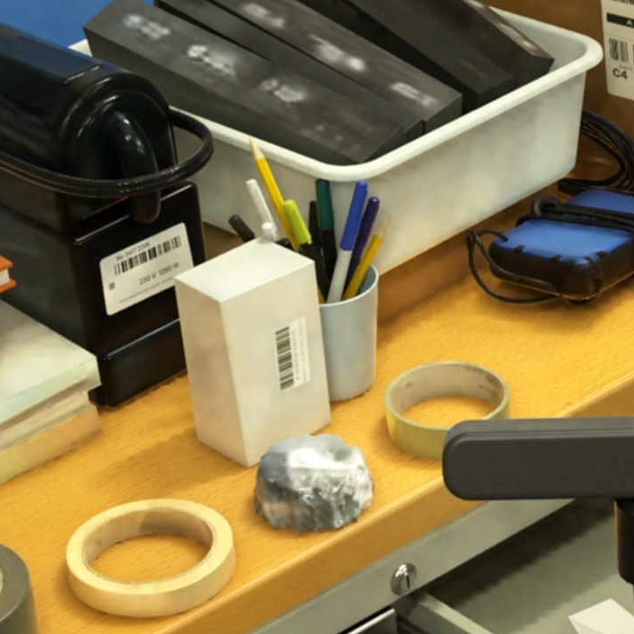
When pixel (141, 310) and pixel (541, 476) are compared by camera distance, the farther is pixel (141, 310).
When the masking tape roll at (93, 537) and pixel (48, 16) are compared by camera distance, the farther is pixel (48, 16).
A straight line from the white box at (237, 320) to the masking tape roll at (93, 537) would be 0.16 meters long.
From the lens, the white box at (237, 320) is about 1.60 meters away.
